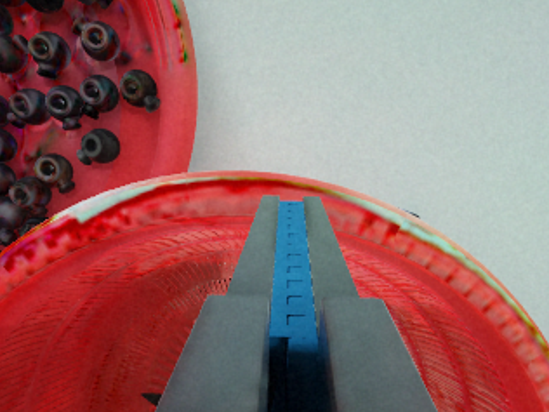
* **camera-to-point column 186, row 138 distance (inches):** 7
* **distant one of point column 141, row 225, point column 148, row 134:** point column 148, row 134
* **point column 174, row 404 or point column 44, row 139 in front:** point column 174, row 404
